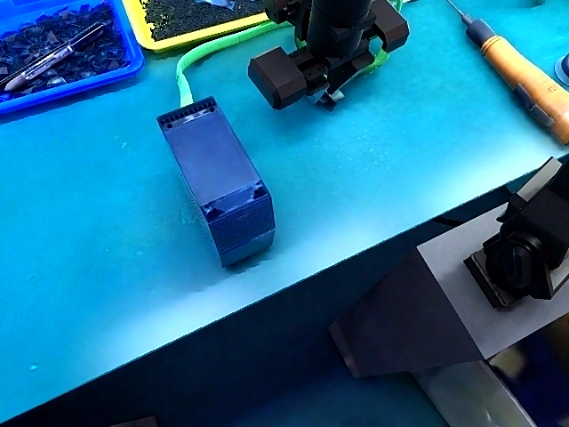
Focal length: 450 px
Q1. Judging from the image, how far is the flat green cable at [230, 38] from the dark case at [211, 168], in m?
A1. The flat green cable at [230, 38] and the dark case at [211, 168] are 0.270 meters apart.

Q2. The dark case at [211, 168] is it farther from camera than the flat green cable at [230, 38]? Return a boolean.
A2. false

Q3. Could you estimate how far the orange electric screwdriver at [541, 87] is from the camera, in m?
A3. The depth of the orange electric screwdriver at [541, 87] is 0.575 meters.

